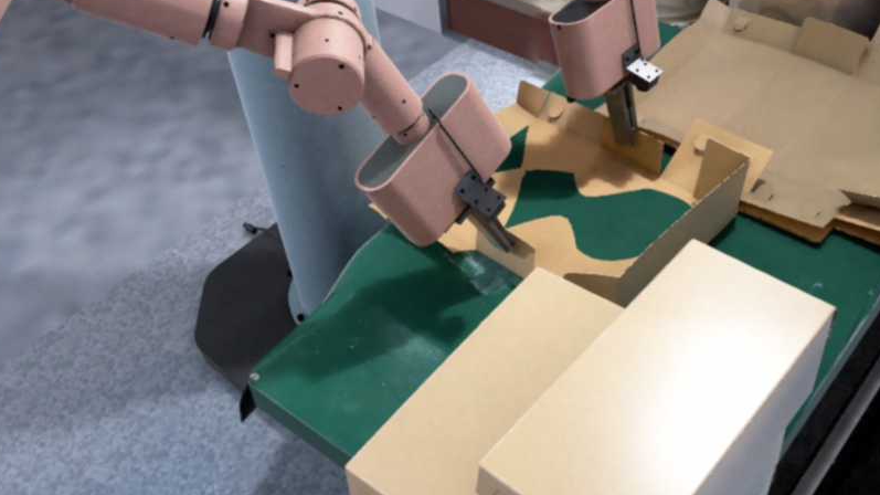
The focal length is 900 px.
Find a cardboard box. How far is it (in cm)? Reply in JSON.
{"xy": [550, 483], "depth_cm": 51.9}
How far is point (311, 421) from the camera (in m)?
0.89
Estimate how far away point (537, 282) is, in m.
0.76
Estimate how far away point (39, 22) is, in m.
2.08
